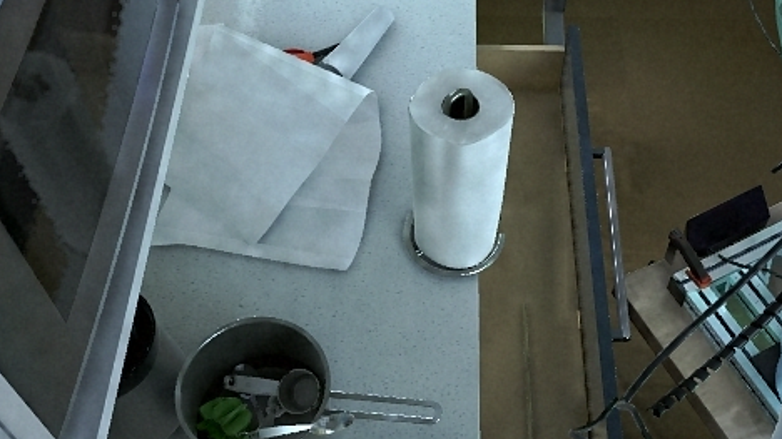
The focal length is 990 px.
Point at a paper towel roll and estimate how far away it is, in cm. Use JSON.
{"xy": [468, 156], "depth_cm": 111.9}
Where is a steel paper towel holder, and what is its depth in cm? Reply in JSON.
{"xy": [431, 269], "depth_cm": 132.2}
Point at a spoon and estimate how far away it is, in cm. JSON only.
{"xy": [333, 424], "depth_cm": 108.6}
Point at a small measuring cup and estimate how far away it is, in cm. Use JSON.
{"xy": [306, 386], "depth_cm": 120.3}
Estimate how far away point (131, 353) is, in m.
1.074
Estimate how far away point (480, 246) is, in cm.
129.3
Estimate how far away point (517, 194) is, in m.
1.617
